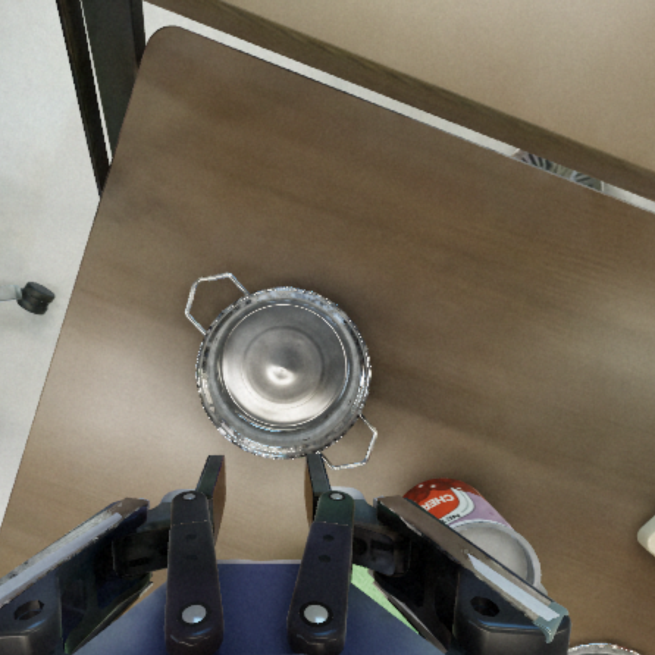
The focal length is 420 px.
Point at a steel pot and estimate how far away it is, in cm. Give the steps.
Location: (316, 366)
Edge pixels: (198, 356), (369, 387)
Size in pixels = sqrt((369 - 198)**2 + (387 - 356)**2) = 174 px
Physical size ~ 10.0 cm
Depth = focal length * physical size / size in pixels = 420 * 10.0 / 174 = 24.1 cm
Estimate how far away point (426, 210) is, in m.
0.253
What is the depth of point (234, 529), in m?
0.283
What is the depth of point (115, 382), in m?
0.272
